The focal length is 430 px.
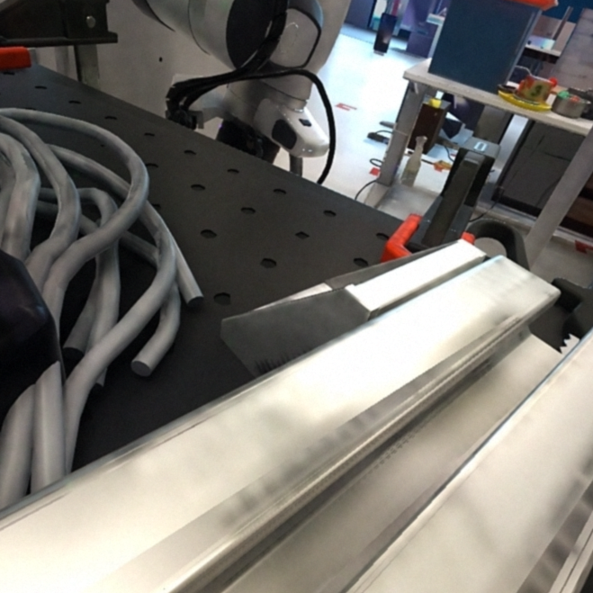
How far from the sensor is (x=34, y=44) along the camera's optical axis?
0.250 m

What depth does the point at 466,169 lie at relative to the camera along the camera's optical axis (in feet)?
0.557

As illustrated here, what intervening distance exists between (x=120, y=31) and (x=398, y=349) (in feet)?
1.800

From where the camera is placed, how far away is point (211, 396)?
100mm

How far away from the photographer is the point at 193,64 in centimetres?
59.0

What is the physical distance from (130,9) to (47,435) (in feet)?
1.783

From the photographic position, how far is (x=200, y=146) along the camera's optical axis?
21.0cm

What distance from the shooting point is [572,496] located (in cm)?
5.0

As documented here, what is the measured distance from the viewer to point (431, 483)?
62mm

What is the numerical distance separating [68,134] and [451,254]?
0.594 ft

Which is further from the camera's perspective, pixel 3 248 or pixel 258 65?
pixel 258 65

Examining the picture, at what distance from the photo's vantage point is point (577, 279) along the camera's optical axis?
1741 mm

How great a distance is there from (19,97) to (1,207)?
0.155 m

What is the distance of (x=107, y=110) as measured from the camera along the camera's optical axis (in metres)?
0.223

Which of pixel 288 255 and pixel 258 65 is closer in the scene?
pixel 288 255

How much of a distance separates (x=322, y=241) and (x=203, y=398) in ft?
0.275

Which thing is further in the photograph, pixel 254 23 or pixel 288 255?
pixel 254 23

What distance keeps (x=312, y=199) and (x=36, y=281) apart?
0.127 metres

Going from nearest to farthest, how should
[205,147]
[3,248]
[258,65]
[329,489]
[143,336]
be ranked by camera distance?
[329,489] < [3,248] < [143,336] < [205,147] < [258,65]

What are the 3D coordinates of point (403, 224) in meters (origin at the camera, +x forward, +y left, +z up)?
(0.167, -0.042, 0.028)

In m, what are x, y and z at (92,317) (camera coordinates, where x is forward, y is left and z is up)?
(0.103, 0.049, -0.005)

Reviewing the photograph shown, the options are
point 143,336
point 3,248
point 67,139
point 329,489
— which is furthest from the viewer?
point 67,139

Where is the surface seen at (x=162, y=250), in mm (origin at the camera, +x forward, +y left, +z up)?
(119, 37, 13)
